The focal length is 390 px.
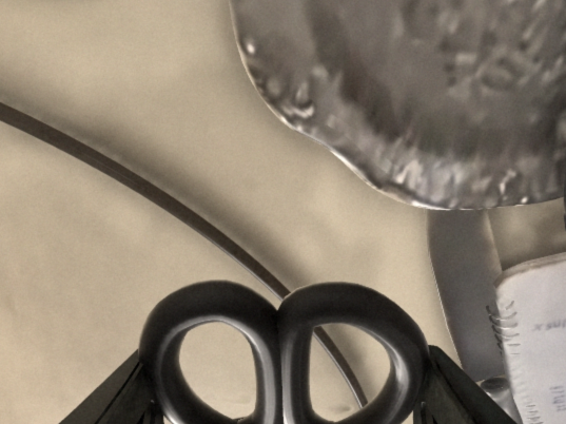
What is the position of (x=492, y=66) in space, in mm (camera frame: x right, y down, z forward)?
(68, -47, 126)

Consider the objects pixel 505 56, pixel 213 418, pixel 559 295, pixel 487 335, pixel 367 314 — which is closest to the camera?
pixel 367 314

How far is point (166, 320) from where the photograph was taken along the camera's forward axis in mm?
79

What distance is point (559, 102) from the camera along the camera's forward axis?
134 mm

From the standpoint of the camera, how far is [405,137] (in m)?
0.13

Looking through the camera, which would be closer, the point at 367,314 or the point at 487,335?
the point at 367,314

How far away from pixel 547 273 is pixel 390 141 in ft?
0.31

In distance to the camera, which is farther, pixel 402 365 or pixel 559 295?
pixel 559 295

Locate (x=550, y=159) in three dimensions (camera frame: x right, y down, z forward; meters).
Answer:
(0.094, -0.018, 0.138)

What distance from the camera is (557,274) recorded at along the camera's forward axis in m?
0.16

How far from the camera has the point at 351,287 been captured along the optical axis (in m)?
0.08

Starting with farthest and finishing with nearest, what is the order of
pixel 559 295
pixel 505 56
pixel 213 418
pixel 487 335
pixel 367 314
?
pixel 487 335, pixel 559 295, pixel 505 56, pixel 213 418, pixel 367 314

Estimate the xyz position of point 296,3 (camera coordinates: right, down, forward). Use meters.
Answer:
(0.004, -0.057, 0.107)

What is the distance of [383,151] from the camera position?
12.9cm

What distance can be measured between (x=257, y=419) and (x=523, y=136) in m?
0.13

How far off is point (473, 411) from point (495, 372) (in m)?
0.15

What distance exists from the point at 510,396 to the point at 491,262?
85 millimetres

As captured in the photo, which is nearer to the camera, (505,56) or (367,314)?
(367,314)

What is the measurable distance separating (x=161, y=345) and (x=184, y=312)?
0.01m

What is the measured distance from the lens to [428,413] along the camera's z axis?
0.299 feet

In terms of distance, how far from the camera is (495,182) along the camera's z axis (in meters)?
0.14

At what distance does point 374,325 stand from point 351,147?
6.3cm

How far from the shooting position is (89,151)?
138 millimetres
